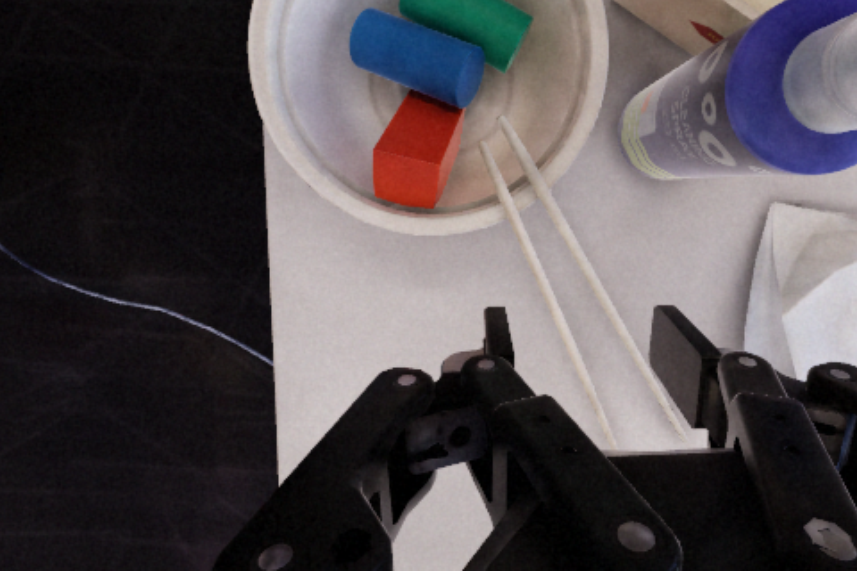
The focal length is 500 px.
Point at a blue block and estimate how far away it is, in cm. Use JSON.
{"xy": [395, 61], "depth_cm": 23.3}
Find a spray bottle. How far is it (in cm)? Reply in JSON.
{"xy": [784, 52], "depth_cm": 13.3}
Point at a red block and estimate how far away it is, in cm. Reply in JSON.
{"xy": [399, 166], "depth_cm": 21.2}
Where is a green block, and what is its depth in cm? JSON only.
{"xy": [507, 31], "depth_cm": 23.1}
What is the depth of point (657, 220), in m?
0.28
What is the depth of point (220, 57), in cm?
100.1
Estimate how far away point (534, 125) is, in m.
0.26
